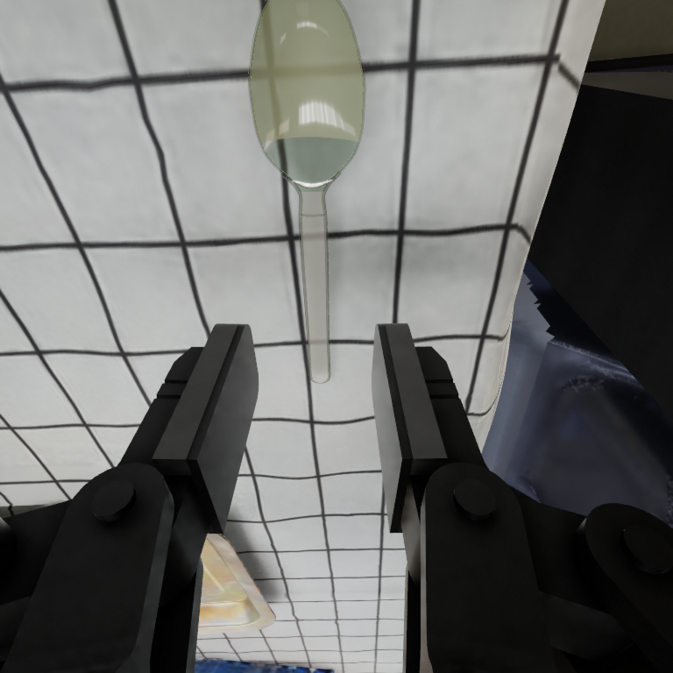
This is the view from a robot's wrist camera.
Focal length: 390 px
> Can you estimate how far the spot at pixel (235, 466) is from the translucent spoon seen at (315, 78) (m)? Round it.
0.10 metres
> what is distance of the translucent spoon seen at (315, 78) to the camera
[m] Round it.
0.10 metres
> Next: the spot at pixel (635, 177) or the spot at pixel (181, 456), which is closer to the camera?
The spot at pixel (181, 456)
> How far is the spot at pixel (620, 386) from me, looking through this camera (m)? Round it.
0.34 metres
